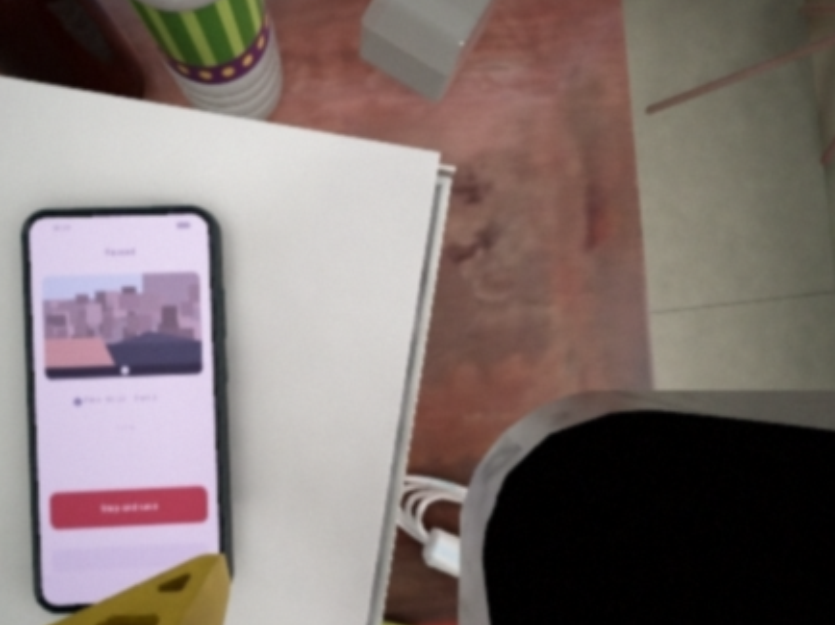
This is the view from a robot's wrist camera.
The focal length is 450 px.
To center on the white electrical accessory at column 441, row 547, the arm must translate right.
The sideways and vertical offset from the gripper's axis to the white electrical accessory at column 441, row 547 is 4cm right and 16cm down.
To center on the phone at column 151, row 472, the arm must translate left.
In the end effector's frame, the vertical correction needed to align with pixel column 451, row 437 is 11cm down.
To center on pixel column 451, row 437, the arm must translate right.
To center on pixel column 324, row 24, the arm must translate left.
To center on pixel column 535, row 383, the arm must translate right.
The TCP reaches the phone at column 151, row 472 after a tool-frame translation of 10cm left, 3cm down and 6cm forward.
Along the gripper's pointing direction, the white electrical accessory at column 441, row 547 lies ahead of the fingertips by 12cm.
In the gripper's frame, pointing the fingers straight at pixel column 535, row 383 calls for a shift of 11cm right and 8cm down.
